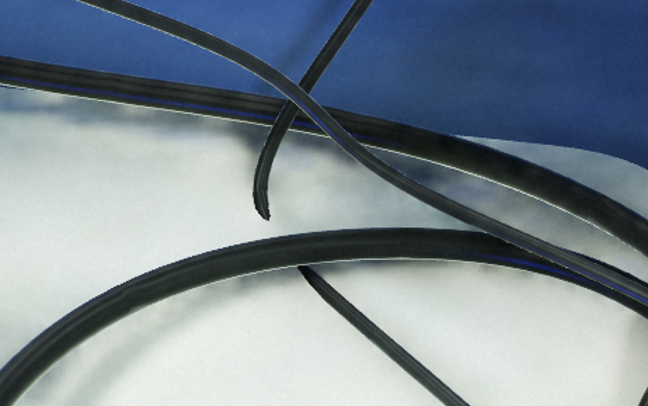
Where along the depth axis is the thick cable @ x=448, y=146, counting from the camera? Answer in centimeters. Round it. Maybe 47 centimeters.
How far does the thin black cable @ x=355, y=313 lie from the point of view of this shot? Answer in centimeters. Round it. Estimated at 45 centimeters.
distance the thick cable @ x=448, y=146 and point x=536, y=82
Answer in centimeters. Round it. 5 centimeters
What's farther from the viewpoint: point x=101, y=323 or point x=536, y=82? Point x=536, y=82 is deeper.
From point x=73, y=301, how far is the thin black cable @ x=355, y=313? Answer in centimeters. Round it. 6 centimeters
